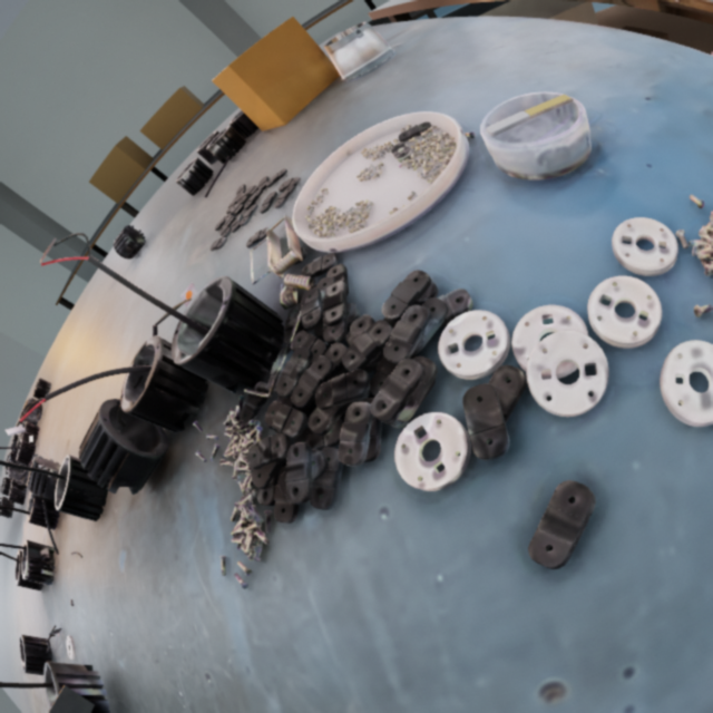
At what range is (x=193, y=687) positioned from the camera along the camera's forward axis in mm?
114

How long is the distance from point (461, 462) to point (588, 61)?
0.865 feet

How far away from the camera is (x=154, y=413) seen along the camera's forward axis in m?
0.18

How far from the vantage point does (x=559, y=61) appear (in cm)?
16.6

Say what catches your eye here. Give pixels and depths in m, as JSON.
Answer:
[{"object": "white disc", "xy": [406, 456], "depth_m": 0.115}, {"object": "white round tray", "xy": [404, 181], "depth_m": 0.185}, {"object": "dark grey clamp", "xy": [403, 299], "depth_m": 0.138}, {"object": "motor housing", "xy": [194, 176], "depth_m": 0.458}]

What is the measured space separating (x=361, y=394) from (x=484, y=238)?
0.08 m

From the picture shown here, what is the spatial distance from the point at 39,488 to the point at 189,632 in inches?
12.18

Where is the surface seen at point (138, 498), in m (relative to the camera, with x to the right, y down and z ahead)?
(-0.149, 0.097, 0.206)

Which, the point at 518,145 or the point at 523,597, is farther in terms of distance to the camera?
the point at 518,145

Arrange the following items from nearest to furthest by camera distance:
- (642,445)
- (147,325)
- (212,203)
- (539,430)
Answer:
(642,445)
(539,430)
(147,325)
(212,203)

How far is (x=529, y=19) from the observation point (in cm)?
21.9

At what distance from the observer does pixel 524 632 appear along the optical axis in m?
0.07

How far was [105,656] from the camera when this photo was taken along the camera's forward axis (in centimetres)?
16.0

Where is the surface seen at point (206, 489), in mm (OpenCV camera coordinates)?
(-77, 69, 168)

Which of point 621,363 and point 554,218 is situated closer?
point 621,363

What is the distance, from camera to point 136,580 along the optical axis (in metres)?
0.17

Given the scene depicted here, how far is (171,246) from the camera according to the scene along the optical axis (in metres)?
0.42

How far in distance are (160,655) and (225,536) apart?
0.10 meters
